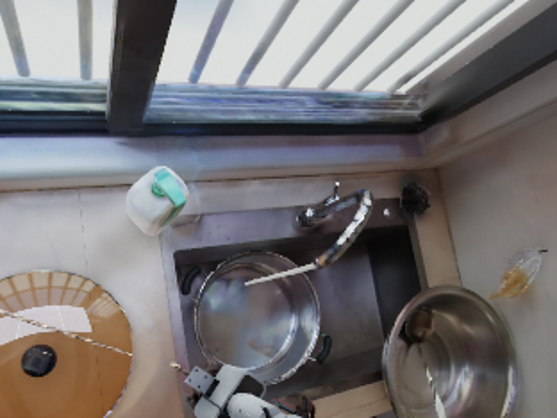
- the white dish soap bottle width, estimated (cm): 9
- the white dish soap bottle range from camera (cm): 74
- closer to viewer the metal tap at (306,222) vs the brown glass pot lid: brown glass pot lid
